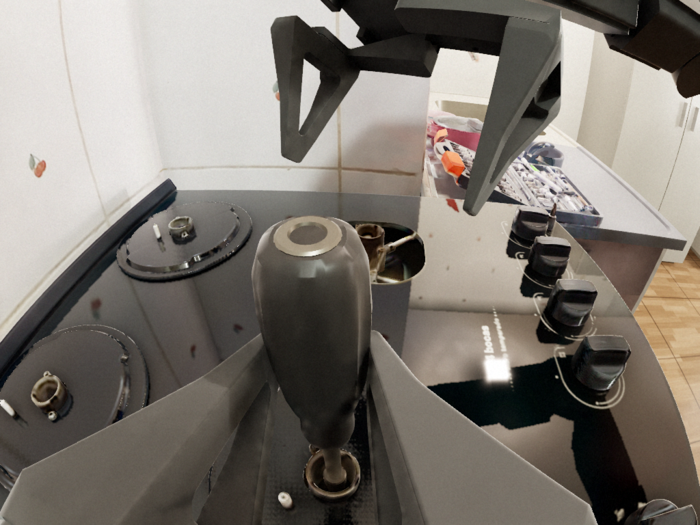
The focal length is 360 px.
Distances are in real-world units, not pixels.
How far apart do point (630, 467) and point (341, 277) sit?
0.241 meters

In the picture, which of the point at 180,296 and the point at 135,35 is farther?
the point at 135,35

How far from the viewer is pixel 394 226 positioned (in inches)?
15.88

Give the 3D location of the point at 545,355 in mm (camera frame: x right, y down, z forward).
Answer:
(149, 71, 241)

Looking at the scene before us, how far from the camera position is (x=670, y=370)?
1.125m

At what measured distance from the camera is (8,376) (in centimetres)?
20.0

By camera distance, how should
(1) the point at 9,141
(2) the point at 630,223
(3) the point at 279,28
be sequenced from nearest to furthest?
(3) the point at 279,28 → (1) the point at 9,141 → (2) the point at 630,223

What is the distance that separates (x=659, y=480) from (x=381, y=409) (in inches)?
9.41

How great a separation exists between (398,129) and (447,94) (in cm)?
111.6

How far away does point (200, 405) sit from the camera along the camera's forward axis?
5.3 cm

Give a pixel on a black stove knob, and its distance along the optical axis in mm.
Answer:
(594,353), 200 mm

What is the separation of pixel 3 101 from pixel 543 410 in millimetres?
579

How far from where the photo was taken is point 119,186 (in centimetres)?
47.9

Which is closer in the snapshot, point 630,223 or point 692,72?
point 692,72

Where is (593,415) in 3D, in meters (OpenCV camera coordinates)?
(0.167, 0.105, 0.193)

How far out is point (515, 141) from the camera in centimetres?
14.4

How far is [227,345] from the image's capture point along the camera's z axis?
255 mm

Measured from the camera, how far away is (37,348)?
22.4 centimetres
